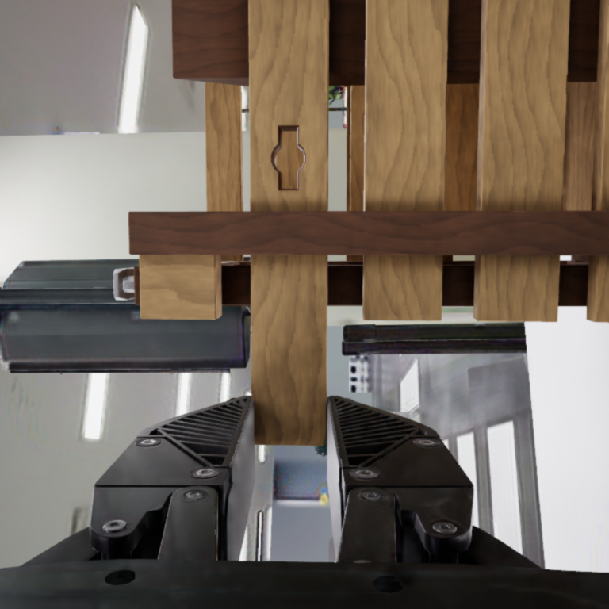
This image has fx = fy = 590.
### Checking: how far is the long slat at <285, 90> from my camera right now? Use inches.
roughly 6.4 inches

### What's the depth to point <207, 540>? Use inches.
roughly 3.3 inches

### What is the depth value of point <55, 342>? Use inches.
roughly 66.4 inches

